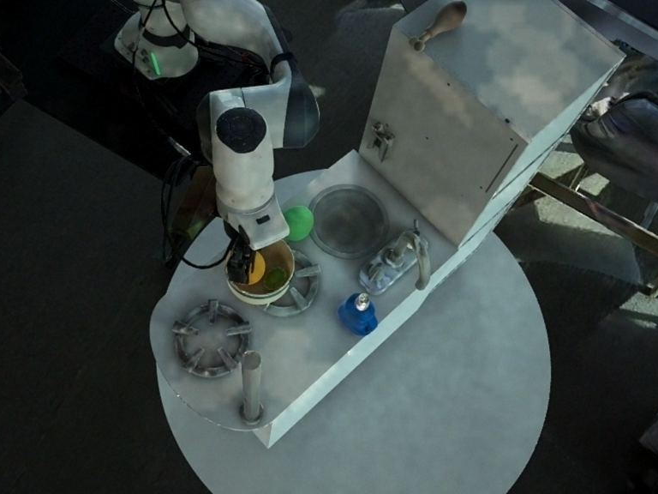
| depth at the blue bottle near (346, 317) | 118.2 centimetres |
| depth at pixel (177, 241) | 100.8 centimetres |
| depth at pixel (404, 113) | 116.9 centimetres |
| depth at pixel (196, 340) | 119.3 centimetres |
